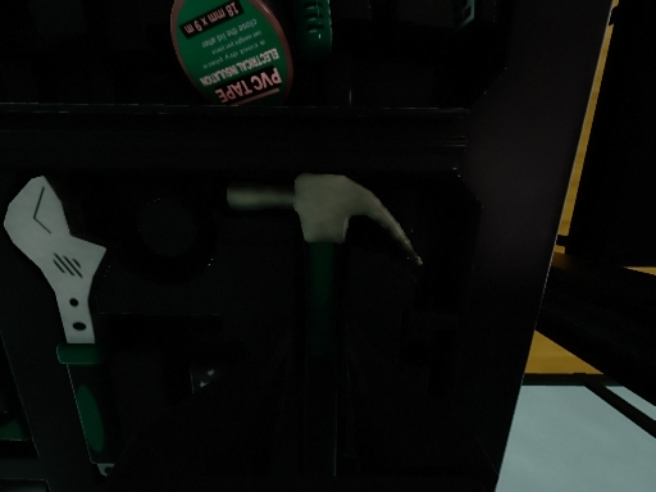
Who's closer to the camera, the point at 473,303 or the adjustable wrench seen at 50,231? the adjustable wrench seen at 50,231
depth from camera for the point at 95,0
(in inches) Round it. 4 in
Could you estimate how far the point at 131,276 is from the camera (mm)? 130 mm
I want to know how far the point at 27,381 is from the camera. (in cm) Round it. 14 cm
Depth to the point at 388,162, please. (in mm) 118 mm
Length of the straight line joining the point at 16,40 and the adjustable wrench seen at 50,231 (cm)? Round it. 9 cm
